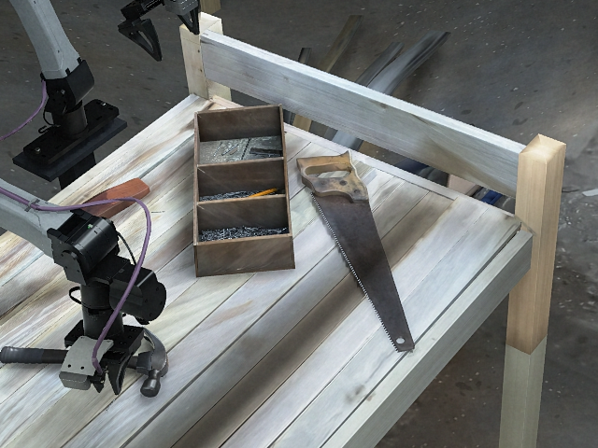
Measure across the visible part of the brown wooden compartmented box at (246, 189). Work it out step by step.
Actual size ≈ 16.5 cm
Edge pixels: (193, 194), (288, 186)
Apparent size = √((288 − 193)² + (194 − 186)²) = 95 px
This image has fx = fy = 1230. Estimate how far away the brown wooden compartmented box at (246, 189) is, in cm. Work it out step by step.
Depth = focal length × actual size / apparent size = 1230 × 16.5 / 95 = 213.6 cm
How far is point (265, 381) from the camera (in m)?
1.890
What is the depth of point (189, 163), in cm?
231.5
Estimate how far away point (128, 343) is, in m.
1.782
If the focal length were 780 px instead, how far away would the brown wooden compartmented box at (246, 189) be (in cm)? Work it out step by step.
Depth = focal length × actual size / apparent size = 780 × 16.5 / 95 = 135.5 cm
